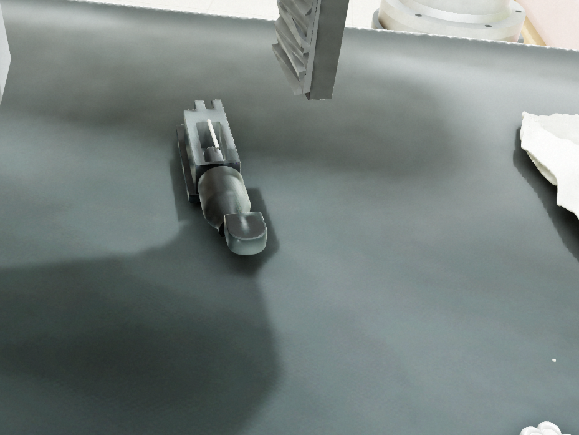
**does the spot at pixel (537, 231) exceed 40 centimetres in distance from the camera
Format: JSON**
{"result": false}

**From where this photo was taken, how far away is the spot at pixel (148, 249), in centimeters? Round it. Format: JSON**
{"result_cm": 17}

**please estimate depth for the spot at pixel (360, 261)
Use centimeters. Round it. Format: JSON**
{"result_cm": 17}

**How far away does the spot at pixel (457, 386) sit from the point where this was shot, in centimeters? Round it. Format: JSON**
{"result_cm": 14}

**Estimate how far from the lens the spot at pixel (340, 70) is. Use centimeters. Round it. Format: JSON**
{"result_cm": 27}

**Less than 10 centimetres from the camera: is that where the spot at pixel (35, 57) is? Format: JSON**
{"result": false}

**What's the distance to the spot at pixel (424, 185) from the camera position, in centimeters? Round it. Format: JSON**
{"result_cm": 20}

